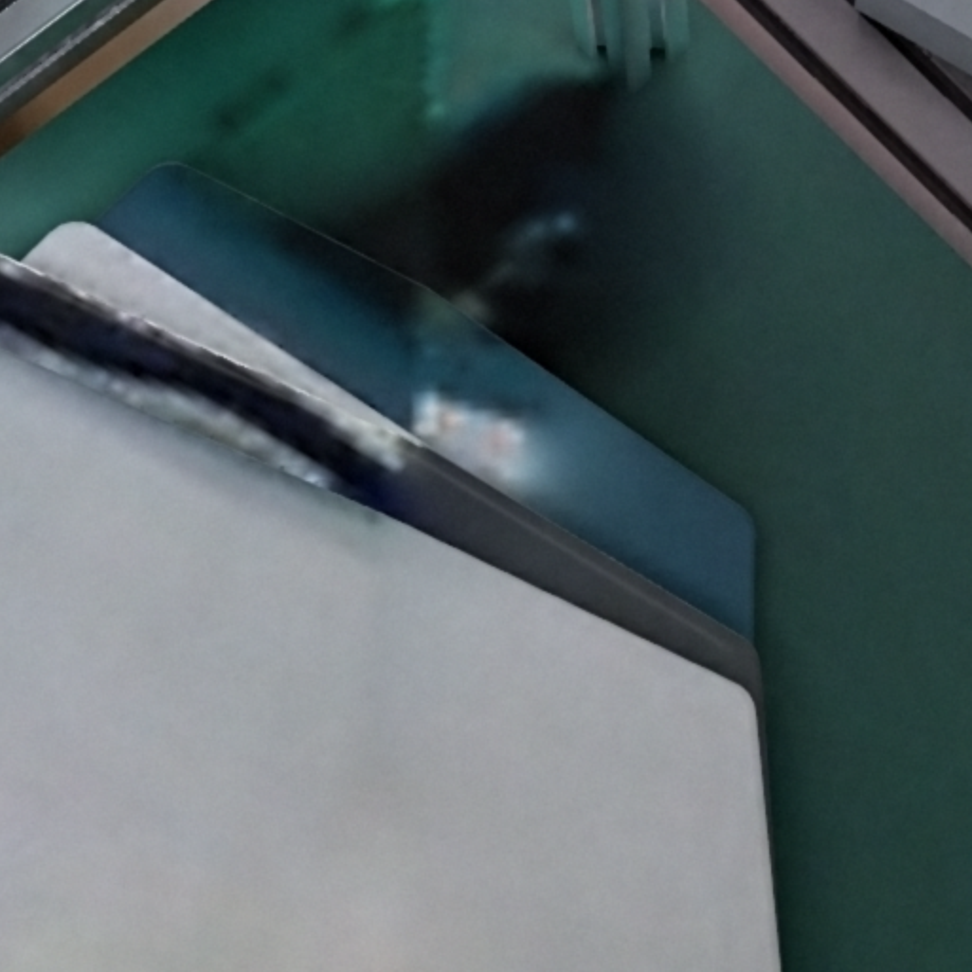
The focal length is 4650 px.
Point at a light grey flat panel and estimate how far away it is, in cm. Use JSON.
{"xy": [127, 275], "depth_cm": 161.4}
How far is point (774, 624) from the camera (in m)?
1.564
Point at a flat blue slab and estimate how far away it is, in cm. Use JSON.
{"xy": [360, 321], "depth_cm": 160.9}
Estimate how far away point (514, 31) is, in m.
1.663
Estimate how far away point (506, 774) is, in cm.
152.2
